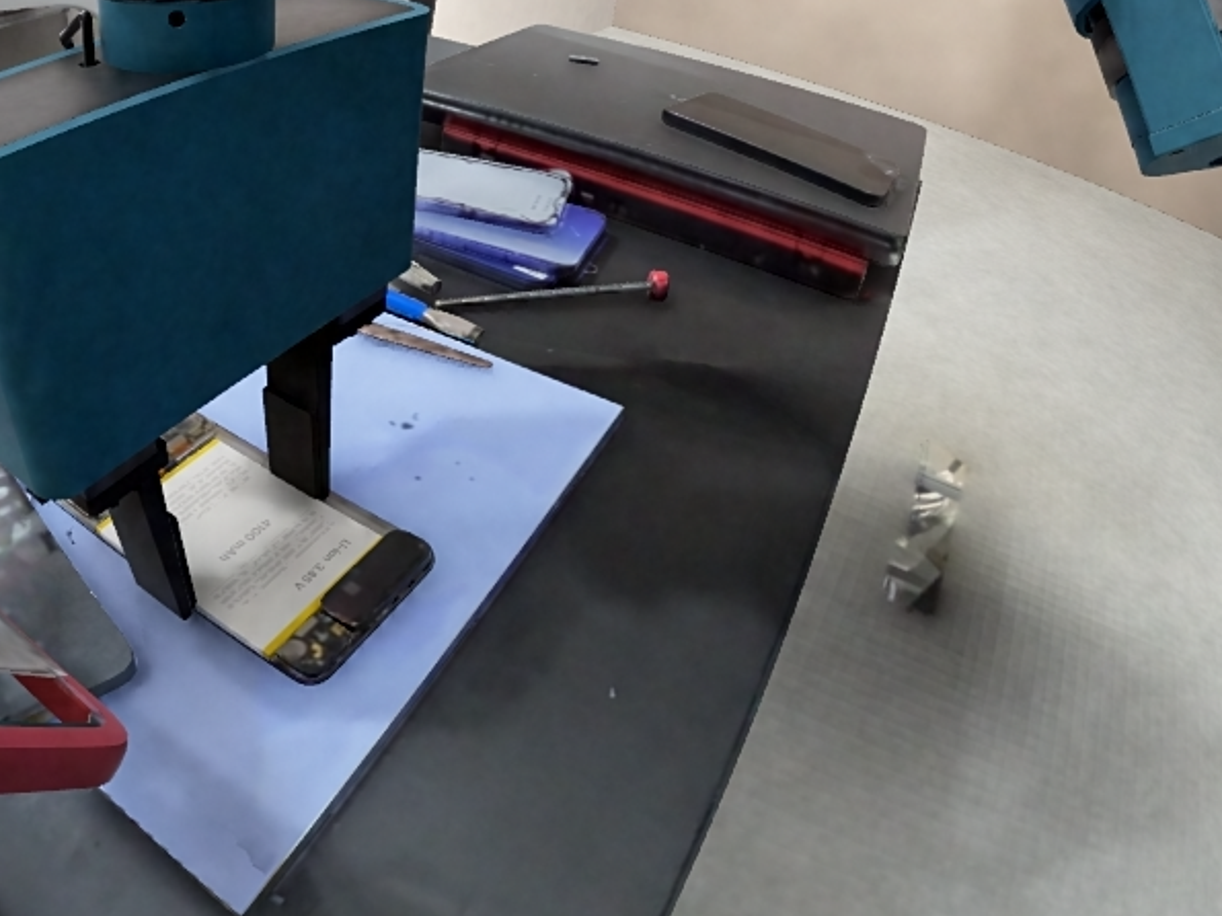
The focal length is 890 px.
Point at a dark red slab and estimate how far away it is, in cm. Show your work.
Location: (590, 187)
Edges: (441, 136), (862, 282)
Span in the image = sqrt((862 - 441)^2 + (282 - 136)^2) = 446 px
Physical span: about 27.7 cm
Depth = focal length * physical span / span in the image = 890 * 27.7 / 446 = 55.3 cm
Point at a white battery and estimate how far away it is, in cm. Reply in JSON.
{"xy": [284, 547], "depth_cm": 28.1}
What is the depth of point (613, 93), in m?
0.596
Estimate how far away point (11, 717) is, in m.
0.206
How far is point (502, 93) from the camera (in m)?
0.565
